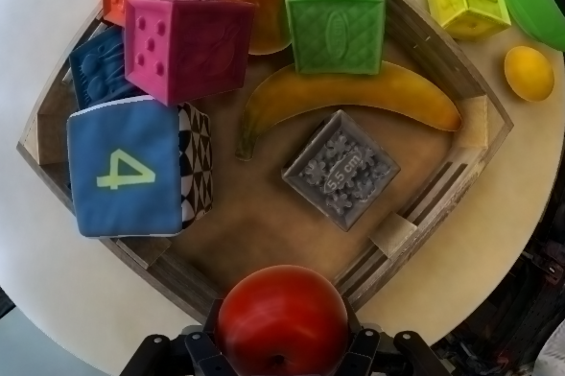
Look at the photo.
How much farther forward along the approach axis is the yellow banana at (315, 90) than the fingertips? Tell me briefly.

Roughly 0.9 inches.

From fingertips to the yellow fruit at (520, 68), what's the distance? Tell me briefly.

Looks like 11.5 inches.

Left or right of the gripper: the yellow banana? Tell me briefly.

Right!

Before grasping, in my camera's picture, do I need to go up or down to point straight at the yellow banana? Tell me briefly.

The gripper should go up.

